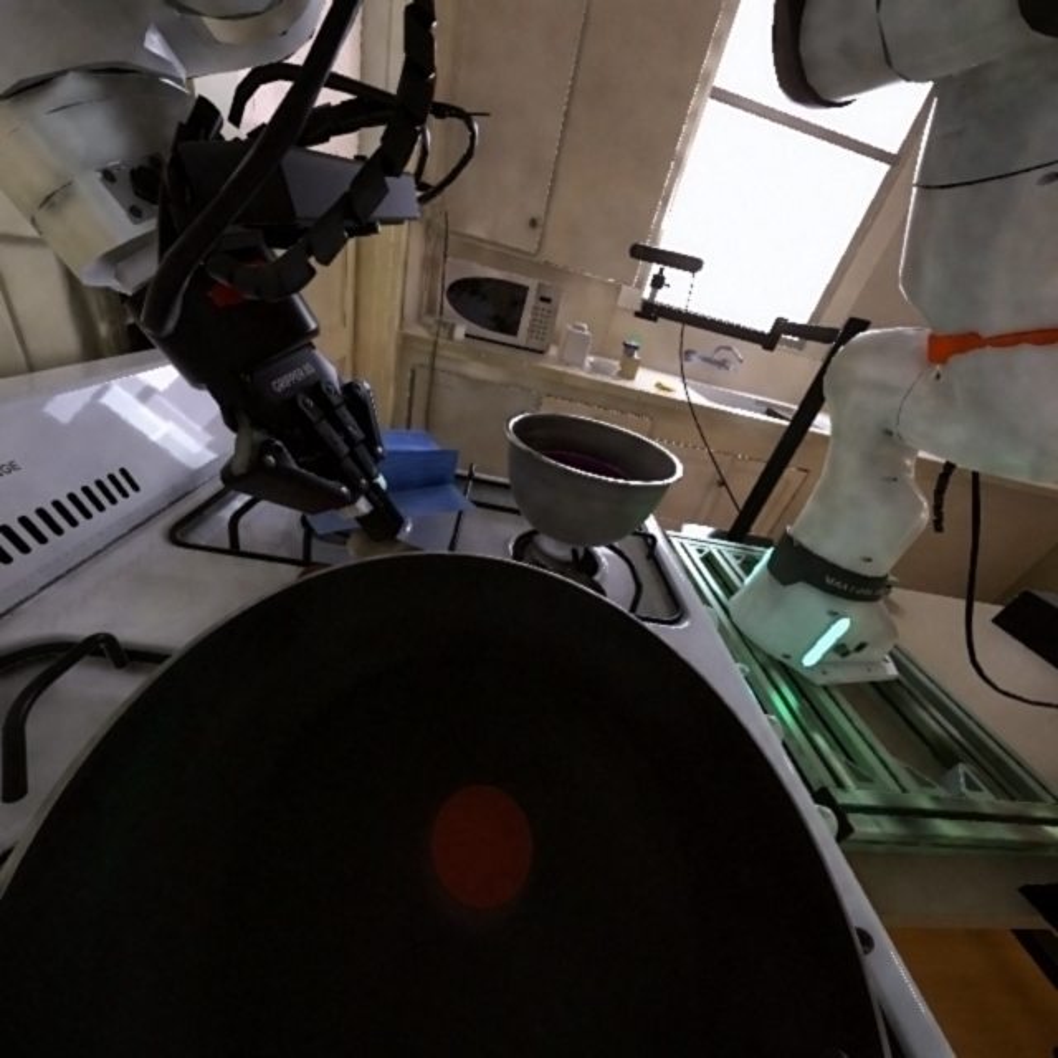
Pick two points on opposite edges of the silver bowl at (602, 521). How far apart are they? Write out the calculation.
Physical size ≈ 14.3 cm
Edge pixels: (507, 457), (657, 507)
Apparent size = √((657 - 507)² + (507 - 457)²) = 158 px
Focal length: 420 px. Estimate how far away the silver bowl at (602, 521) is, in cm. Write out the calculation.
Distance = focal length · physical size / apparent size = 420 · 14.3 / 158 = 38.0 cm
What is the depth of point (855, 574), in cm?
47.5
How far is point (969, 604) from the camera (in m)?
0.52
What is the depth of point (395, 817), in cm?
17.2
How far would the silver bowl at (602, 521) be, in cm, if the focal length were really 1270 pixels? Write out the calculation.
Distance = focal length · physical size / apparent size = 1270 · 14.3 / 158 = 114.9 cm
